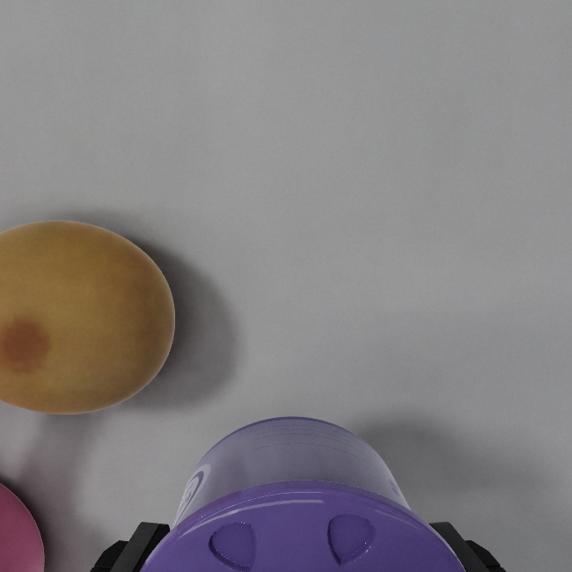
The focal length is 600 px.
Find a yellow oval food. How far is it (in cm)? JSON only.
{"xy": [33, 327], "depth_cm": 17.3}
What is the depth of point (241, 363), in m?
0.231
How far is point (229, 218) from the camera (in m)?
0.218
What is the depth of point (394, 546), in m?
0.119
